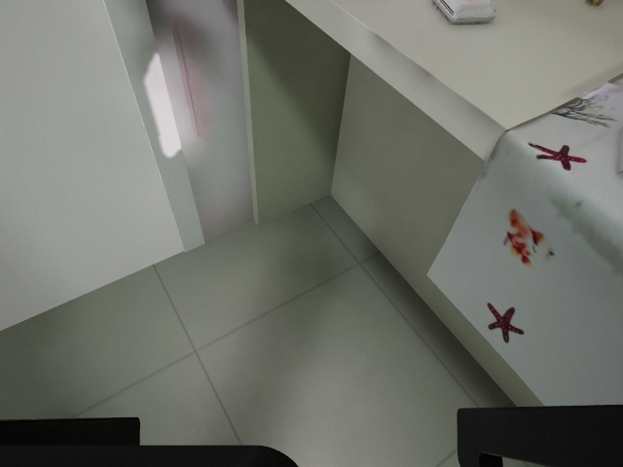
**Question:** Need the farther of the spot at pixel [323, 140] and the spot at pixel [561, 412] from the camera.
**Answer:** the spot at pixel [323, 140]

**Question:** Need the farther of the spot at pixel [562, 173] and the spot at pixel [363, 98] from the camera.
**Answer:** the spot at pixel [363, 98]

**Question:** Need the farther of the spot at pixel [480, 287] and the spot at pixel [326, 192] from the camera.
**Answer:** the spot at pixel [326, 192]

**Question:** From where this photo was taken, how far away is the spot at pixel [506, 262]? Answer in m. Round it.
**Answer:** 0.34 metres

